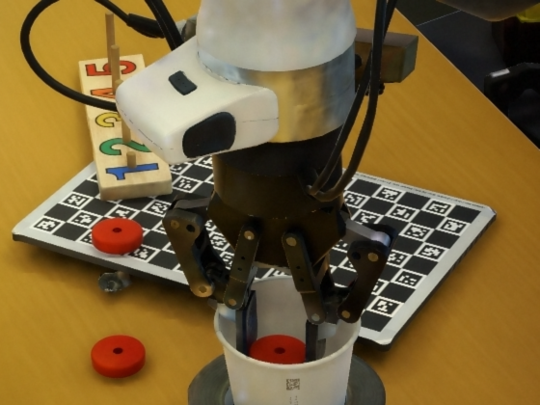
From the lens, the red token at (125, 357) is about 1.4 m away.
